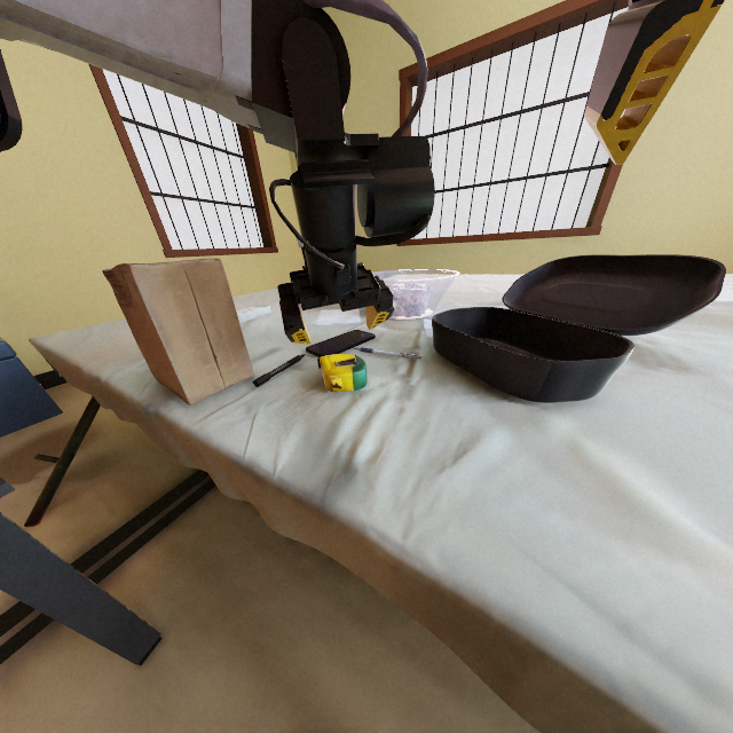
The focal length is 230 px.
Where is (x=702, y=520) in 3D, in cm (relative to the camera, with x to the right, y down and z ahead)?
(27.1, 12.4, 18.3)

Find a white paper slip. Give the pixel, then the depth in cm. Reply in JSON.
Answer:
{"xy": [326, 318], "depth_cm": 77.0}

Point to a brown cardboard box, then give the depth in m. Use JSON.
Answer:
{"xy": [189, 312], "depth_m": 0.327}

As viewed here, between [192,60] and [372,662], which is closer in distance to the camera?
[192,60]

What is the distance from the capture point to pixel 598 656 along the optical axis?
0.126m

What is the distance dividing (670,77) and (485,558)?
29.6cm

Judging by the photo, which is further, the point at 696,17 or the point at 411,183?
the point at 411,183

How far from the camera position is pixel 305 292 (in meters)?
0.274

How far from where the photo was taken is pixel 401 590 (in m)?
0.209

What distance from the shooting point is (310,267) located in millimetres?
247

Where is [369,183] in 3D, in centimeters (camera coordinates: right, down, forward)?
(0.2, -15.5, 19.3)

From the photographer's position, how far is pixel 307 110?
0.515 ft

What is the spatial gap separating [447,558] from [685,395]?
1.432 feet

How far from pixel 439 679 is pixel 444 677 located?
0.037ft

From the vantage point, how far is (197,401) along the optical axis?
0.363 metres

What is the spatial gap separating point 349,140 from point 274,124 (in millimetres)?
59

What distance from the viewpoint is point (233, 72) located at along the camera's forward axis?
0.479 ft

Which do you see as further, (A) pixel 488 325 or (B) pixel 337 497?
(A) pixel 488 325

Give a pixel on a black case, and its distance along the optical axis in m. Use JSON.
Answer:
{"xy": [560, 353], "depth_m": 0.424}

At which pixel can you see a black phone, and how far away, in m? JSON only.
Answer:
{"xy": [340, 346], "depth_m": 0.524}

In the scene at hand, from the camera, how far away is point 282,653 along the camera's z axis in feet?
1.463
